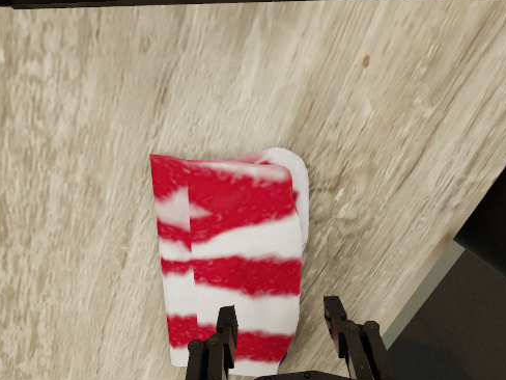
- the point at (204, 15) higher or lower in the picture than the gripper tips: Higher
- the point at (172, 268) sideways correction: Left 8.2 centimetres
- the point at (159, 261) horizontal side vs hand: Left
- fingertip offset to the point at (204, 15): Left 4.4 centimetres, up 16.6 centimetres, forward 6.8 centimetres
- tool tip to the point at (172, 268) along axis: 5.9 centimetres
